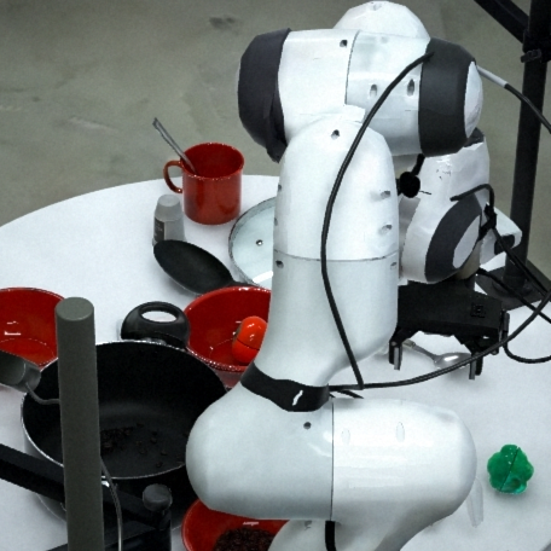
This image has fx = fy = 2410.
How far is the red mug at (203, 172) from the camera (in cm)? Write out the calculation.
Physical span: about 11.0 cm
Edges: (203, 144), (203, 224)
Span in the image = 224 - 144 = 80 px
Distance = focal length * physical span / span in the image = 2410 * 11.0 / 80 = 331.4 cm
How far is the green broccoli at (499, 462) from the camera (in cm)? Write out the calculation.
Physical span: about 5.0 cm
Edges: (490, 484), (507, 444)
Span in the image = sqrt((507 - 490)^2 + (484 - 444)^2) = 43 px
Distance = focal length * physical span / span in the image = 2410 * 5.0 / 43 = 280.2 cm
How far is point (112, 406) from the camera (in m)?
2.912
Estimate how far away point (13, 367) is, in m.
2.244
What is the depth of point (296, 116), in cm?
209.3
